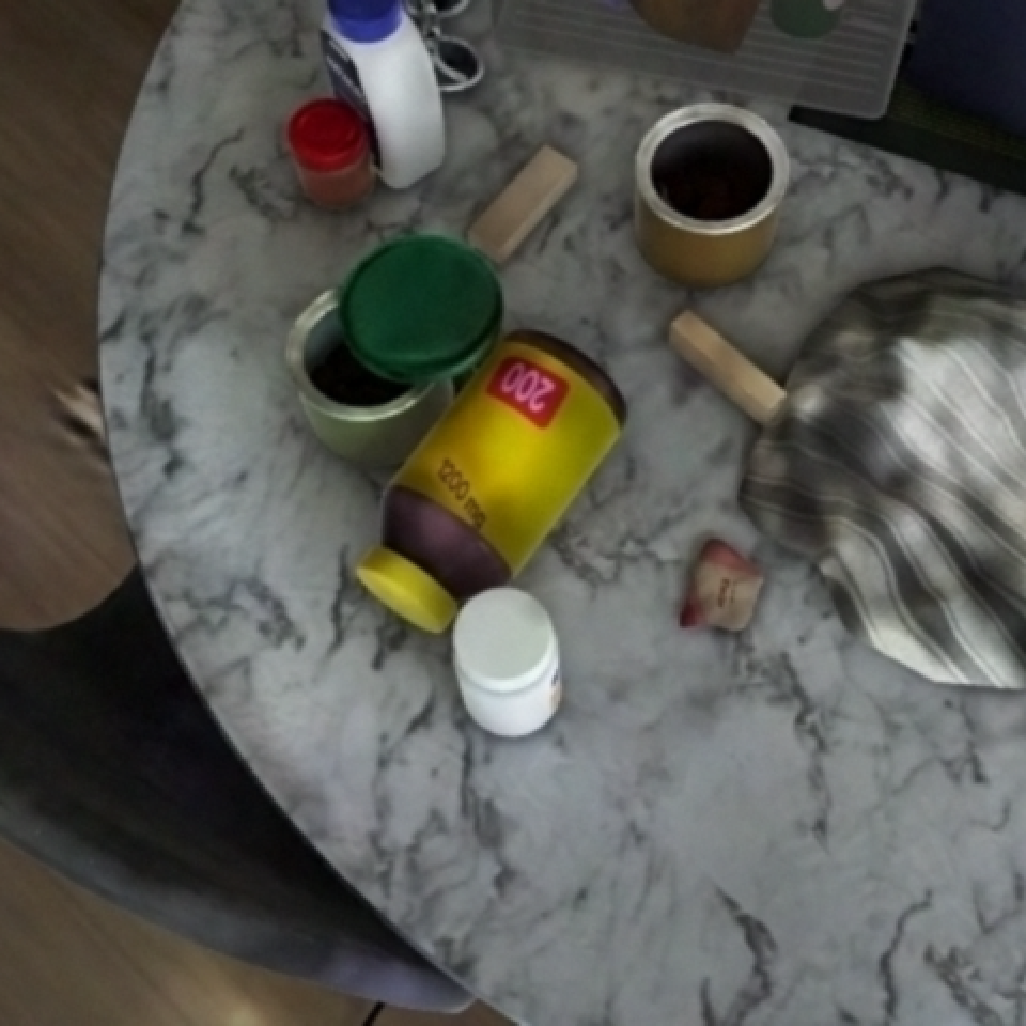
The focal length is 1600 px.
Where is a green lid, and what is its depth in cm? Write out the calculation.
Pixel: (426, 293)
Edge pixels: (337, 309), (503, 309)
Apparent span = 503 - 337 = 166 px
Real span: about 8.9 cm
Distance from the camera = focal length * real span / apparent span = 1600 * 8.9 / 166 = 85.8 cm
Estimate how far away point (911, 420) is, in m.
0.852
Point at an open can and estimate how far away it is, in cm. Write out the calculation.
Pixel: (691, 229)
Edge pixels: (708, 288), (713, 102)
Apparent span = sqrt((713 - 708)^2 + (288 - 102)^2) = 186 px
Real span: about 10.4 cm
Distance from the camera = focal length * real span / apparent span = 1600 * 10.4 / 186 = 89.5 cm
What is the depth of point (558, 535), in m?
0.873
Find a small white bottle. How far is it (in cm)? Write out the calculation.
Pixel: (490, 644)
Edge pixels: (453, 661), (559, 661)
Apparent span = 559 - 453 = 106 px
Real span: about 5.1 cm
Distance from the camera = focal length * real span / apparent span = 1600 * 5.1 / 106 = 77.0 cm
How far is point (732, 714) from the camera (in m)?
0.832
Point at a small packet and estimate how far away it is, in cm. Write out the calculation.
Pixel: (725, 586)
Edge pixels: (712, 623), (736, 551)
Apparent span = sqrt((736 - 712)^2 + (623 - 551)^2) = 76 px
Real span: about 4.2 cm
Distance from the camera = focal length * real span / apparent span = 1600 * 4.2 / 76 = 88.4 cm
